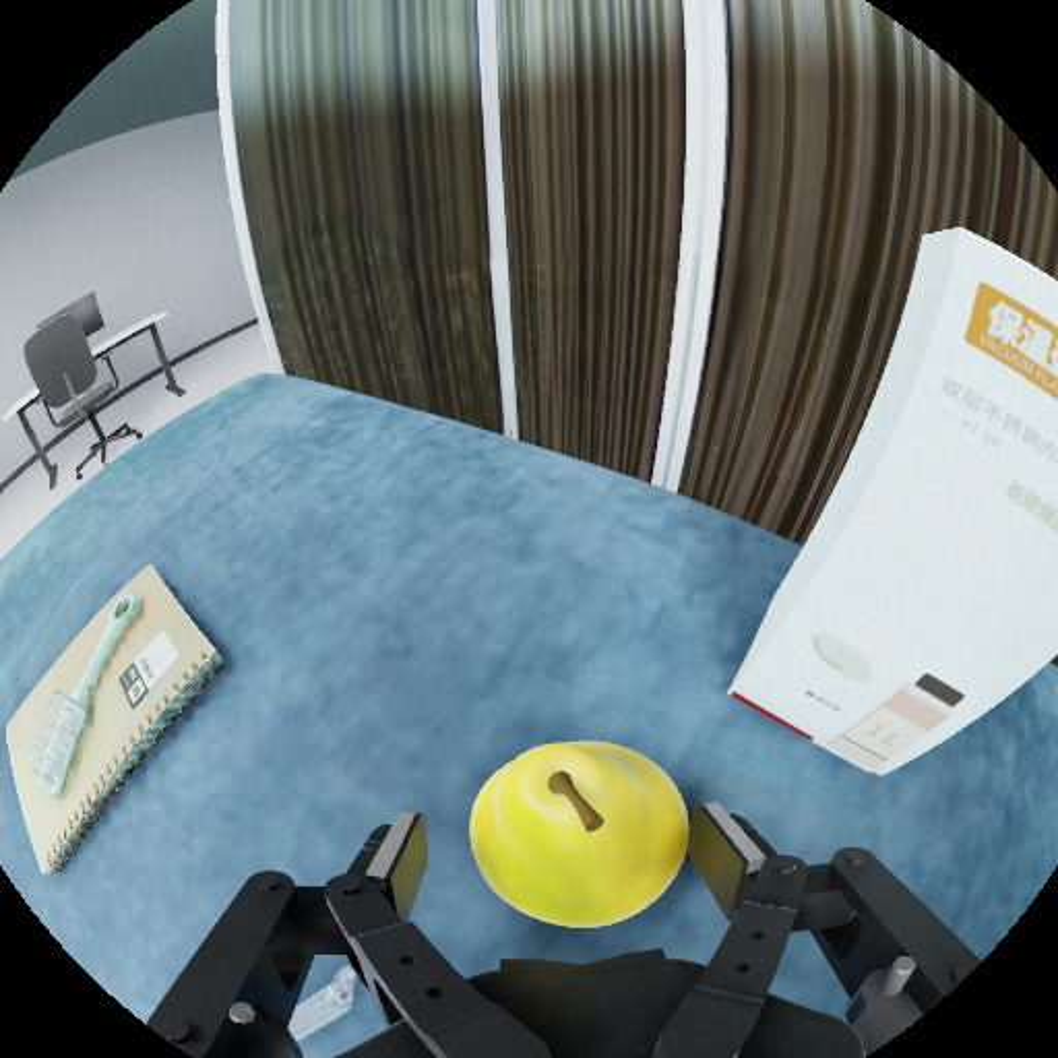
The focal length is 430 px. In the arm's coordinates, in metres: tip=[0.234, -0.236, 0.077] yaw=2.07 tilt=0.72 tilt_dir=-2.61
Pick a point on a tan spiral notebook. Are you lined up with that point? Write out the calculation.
Tan spiral notebook: at (151, 666)
Spot straight below the gripper: (557, 842)
Gap right in the image ≈ -0.243 m
Gap up in the image ≈ 0.061 m
Image right, in the arm's axes = (cos(yaw), sin(yaw)) = (cos(2.07), sin(2.07)) = (-0.479, 0.878)
Image up, in the arm's axes = (-sin(yaw), cos(yaw)) = (-0.878, -0.479)
Move = gap right · image right + gap up · image up = -0.243 · (-0.479, 0.878) + 0.061 · (-0.878, -0.479) = (0.063, -0.243) m
Goal = tip + move = (0.234, -0.236) + (0.063, -0.243) = (0.297, -0.479) m
Length of the move = √(0.063² + (-0.243)²) = 0.251 m
Lined up (within 0.02 m)? 0.251 ≥ 0.02, so no
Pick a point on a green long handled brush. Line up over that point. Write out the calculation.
Green long handled brush: at (77, 711)
Spot straight below the gripper: (557, 842)
Gap right in the image ≈ -0.299 m
Gap up in the image ≈ 0.012 m
Image right, in the arm's axes = (cos(yaw), sin(yaw)) = (cos(2.07), sin(2.07)) = (-0.479, 0.878)
Image up, in the arm's axes = (-sin(yaw), cos(yaw)) = (-0.878, -0.479)
Move = gap right · image right + gap up · image up = -0.299 · (-0.479, 0.878) + 0.012 · (-0.878, -0.479) = (0.133, -0.268) m
Goal = tip + move = (0.234, -0.236) + (0.133, -0.268) = (0.367, -0.504) m
Length of the move = √(0.133² + (-0.268)²) = 0.299 m
Lined up before the move (within 0.02 m)? 0.299 ≥ 0.02, so no
